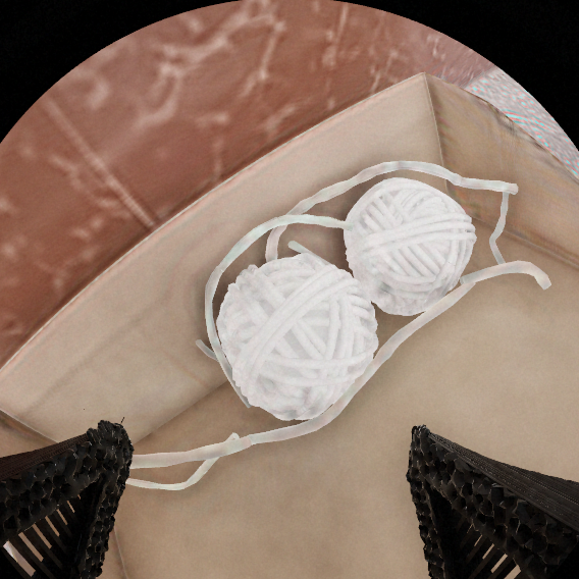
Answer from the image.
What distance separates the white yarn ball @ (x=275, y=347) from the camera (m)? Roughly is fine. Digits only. 0.12
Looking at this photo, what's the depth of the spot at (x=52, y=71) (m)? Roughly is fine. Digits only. 0.01
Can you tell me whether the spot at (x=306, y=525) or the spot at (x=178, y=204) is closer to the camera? spot at (x=306, y=525)
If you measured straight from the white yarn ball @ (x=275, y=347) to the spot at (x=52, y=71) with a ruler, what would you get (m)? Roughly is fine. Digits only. 0.12
